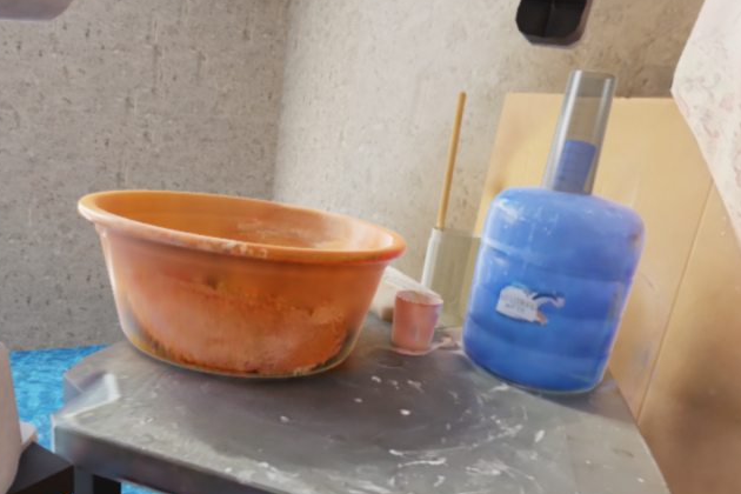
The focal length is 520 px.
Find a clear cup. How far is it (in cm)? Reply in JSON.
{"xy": [586, 119], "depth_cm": 73.9}
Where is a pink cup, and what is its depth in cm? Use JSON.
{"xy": [412, 325], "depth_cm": 85.8}
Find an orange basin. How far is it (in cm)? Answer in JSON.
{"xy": [322, 289], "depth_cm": 64.0}
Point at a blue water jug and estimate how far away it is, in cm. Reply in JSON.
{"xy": [554, 287], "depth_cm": 74.1}
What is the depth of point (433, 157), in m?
1.54
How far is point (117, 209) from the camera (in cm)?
77.9
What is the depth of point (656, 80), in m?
1.01
